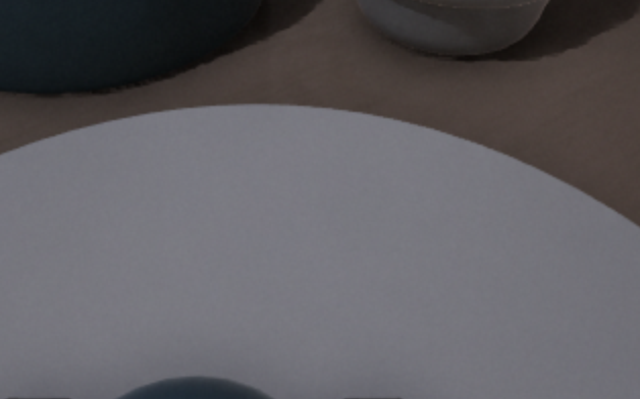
[request] Please report the distance between the lens and the surface at [382, 300]. (Unit: centimeters)
[reply] 10.4 cm
[request] Checking: how far is the surface at [569, 247] from the surface at [532, 145]? (Unit: centimeters)
[reply] 5.2 cm
[request] distance the surface at [435, 220] and the surface at [382, 300]
(Unit: centimeters)
[reply] 2.0 cm
[request] Which is the more distant of the surface at [532, 145] and the surface at [569, 247]?
[reply] the surface at [532, 145]
[request] depth of the surface at [598, 377]
(Unit: centimeters)
[reply] 9.6 cm
